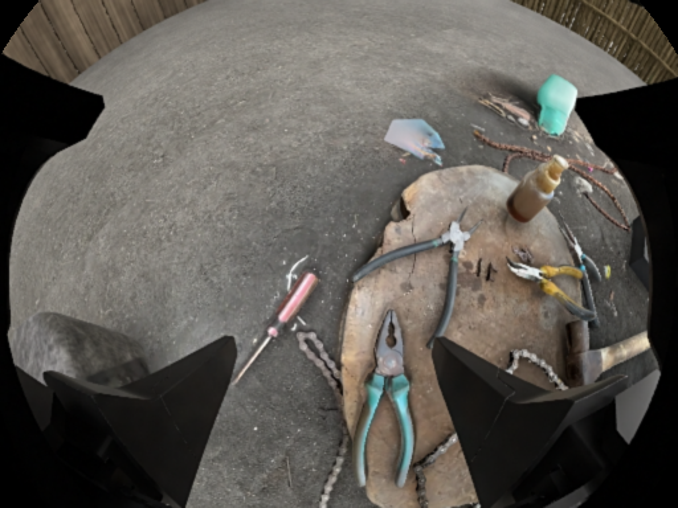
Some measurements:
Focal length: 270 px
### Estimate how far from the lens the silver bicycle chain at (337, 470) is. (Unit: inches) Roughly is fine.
8 in

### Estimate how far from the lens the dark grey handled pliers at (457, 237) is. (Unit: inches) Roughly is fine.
10 in

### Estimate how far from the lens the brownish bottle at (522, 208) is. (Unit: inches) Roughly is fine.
10 in

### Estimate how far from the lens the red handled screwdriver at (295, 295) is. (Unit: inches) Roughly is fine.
11 in

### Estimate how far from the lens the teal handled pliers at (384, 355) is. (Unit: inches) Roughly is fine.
8 in

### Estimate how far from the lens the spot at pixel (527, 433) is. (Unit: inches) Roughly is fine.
2 in

